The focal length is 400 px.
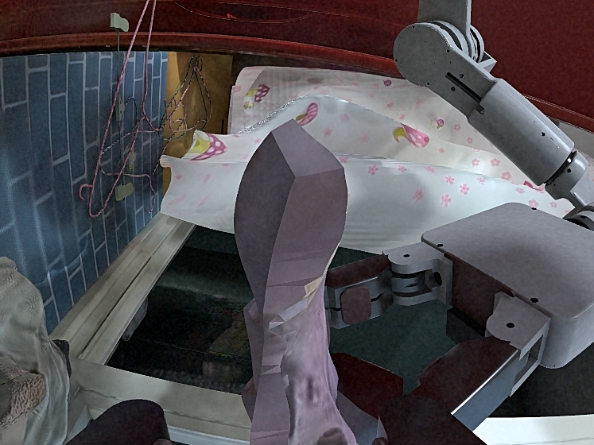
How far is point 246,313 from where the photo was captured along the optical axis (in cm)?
23.0

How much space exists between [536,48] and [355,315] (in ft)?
2.65

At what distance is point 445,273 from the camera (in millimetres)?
273

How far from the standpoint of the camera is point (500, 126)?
40.7cm

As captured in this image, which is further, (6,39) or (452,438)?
(6,39)

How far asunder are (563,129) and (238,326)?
143.0 cm

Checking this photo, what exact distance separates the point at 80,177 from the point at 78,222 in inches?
2.33

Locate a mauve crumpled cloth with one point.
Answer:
(297, 175)

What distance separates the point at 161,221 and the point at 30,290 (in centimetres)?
55.1

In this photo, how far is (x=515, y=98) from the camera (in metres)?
0.40

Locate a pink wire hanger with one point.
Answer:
(145, 72)

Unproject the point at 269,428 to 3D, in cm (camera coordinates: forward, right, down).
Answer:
(11.1, -0.8, 6.4)

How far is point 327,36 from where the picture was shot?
751 mm

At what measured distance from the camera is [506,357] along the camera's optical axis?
173 mm

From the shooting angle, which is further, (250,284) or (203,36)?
(203,36)

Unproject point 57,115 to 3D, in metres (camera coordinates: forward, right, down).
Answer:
(0.381, -0.268, -0.124)

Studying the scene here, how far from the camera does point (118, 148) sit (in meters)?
0.55

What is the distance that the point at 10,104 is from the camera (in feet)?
0.98

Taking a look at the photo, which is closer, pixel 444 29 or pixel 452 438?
pixel 452 438
